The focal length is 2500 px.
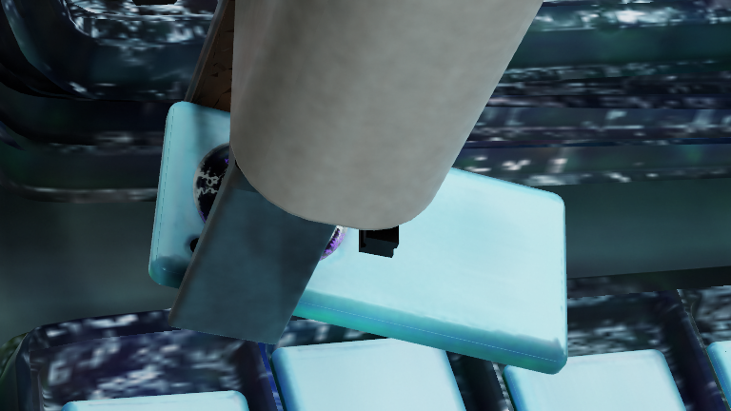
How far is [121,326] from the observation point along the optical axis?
728mm

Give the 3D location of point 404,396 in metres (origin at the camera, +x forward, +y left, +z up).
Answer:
(0.744, -0.011, -0.057)

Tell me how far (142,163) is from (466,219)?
0.17 meters

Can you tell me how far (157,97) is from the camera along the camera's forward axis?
0.72 m

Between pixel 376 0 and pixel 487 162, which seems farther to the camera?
pixel 487 162

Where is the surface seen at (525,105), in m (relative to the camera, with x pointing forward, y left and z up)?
(0.793, -0.051, 0.032)

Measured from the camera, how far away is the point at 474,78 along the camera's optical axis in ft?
1.53

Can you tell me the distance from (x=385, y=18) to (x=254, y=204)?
4.36 inches

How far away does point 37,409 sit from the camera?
2.306ft

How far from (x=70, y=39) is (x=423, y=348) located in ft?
0.47

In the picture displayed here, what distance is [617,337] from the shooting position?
79.0 centimetres

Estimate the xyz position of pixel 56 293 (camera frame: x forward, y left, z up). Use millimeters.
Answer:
(749, 93, -26)

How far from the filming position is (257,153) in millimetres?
492

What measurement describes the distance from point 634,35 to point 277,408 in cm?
16.2

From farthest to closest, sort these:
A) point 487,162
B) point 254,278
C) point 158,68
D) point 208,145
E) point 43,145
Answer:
point 487,162
point 43,145
point 158,68
point 208,145
point 254,278

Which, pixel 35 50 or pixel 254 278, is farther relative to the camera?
pixel 35 50

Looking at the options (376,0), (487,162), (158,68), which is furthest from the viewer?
(487,162)

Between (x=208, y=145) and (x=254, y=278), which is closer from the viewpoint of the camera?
(x=254, y=278)

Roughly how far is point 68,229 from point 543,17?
0.521ft

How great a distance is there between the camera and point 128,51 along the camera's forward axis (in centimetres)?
70.8

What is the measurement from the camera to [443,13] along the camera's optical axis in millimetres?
448

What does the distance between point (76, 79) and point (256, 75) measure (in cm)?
23.5

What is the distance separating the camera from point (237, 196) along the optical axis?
0.55 meters
